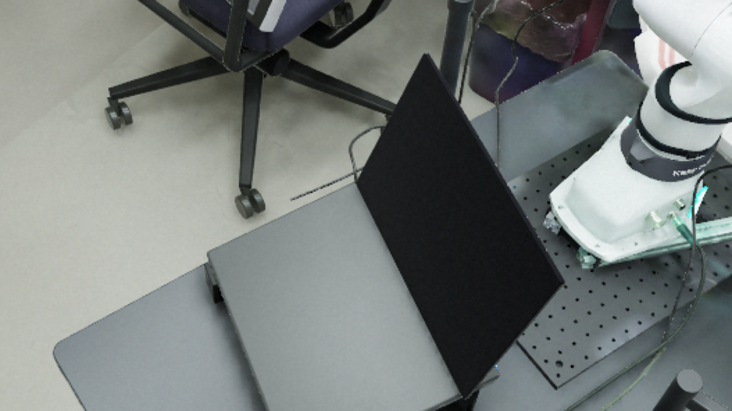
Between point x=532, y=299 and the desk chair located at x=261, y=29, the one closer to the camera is point x=532, y=299.
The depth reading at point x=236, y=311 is 1.41 metres.
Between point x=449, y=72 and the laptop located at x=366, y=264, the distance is 0.30 metres.
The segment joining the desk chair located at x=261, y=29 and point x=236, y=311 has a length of 0.87 metres.
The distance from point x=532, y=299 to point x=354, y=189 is 0.39 metres.
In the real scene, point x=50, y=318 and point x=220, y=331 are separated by 0.97 metres, point to point.
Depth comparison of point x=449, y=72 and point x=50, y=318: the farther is point x=50, y=318.
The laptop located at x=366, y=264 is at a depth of 1.41 metres.
